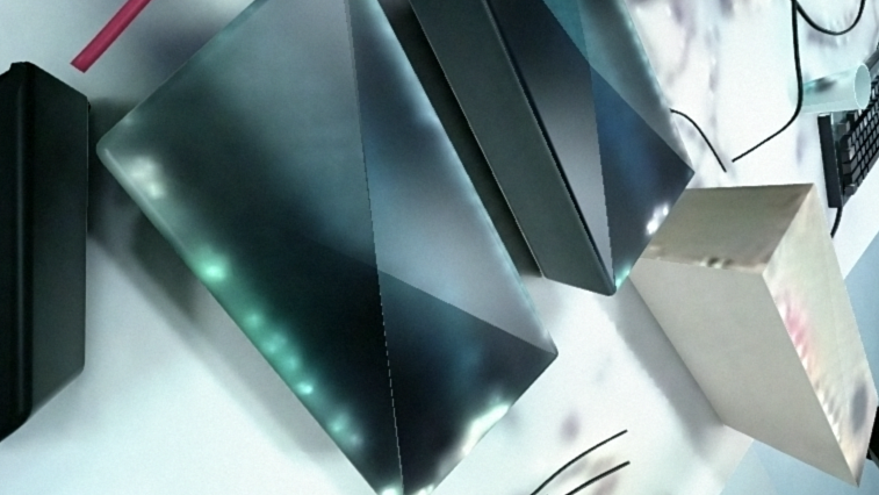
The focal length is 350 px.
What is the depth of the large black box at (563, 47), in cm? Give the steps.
Real size ≈ 11.2 cm
Edge pixels: (457, 99), (630, 16)
Size in the image = √((630 − 457)² + (99 − 16)²) = 192 px
Distance = focal length × real size / size in the image = 350 × 11.2 / 192 = 20.4 cm
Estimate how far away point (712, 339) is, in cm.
29.7
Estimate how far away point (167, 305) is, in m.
0.169
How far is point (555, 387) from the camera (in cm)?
28.2
